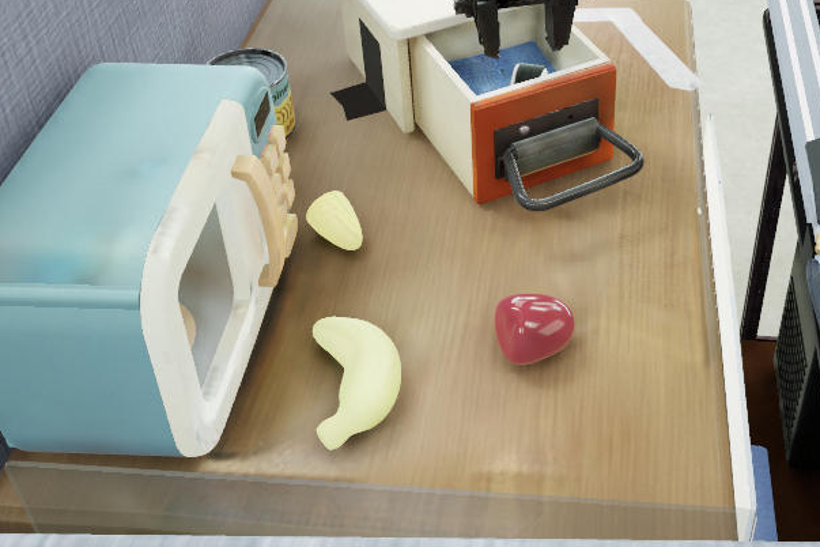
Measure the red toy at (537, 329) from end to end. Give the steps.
Real size ≈ 4.8 cm
Opposite edges: (495, 329), (573, 329)
Apparent size = 573 - 495 = 78 px
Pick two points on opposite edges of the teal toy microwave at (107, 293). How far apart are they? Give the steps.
Real size ≈ 22.7 cm
Opposite edges: (48, 451), (194, 65)
Apparent size = √((194 - 48)² + (451 - 65)²) = 413 px
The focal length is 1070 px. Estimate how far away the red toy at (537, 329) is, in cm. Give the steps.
Depth = focal length · real size / apparent size = 1070 · 4.8 / 78 = 65.8 cm
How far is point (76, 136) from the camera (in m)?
0.583
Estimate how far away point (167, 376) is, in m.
0.525
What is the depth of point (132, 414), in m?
0.542
